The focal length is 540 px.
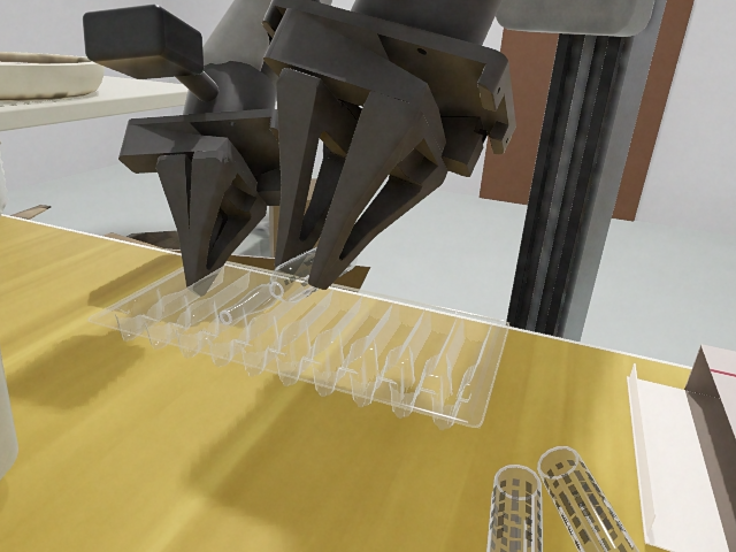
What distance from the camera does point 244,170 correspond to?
0.33 m

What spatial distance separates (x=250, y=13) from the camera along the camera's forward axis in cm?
33.8

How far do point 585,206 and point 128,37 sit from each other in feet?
2.22

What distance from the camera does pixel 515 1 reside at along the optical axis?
640 mm

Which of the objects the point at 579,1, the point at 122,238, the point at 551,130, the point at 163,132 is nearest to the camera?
the point at 163,132

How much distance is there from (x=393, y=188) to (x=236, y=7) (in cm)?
18.8

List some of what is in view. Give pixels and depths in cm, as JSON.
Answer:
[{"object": "glass vial", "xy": [296, 285], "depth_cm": 21.4}, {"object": "clear plastic vial tray", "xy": [439, 362], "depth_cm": 24.6}]

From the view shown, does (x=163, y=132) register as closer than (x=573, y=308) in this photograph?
Yes

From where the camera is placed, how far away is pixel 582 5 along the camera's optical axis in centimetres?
59.0

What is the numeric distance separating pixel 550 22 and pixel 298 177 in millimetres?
540

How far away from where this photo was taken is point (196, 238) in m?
0.31

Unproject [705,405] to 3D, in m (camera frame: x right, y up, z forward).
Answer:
(0.160, -0.061, 0.253)

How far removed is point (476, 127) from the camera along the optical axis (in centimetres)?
23.1

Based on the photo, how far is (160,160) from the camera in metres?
0.31

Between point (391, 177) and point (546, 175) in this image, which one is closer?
point (391, 177)

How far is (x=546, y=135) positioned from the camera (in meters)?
0.77

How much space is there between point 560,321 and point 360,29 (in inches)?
29.22

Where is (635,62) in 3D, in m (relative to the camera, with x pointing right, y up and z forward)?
(0.356, 0.284, 0.712)
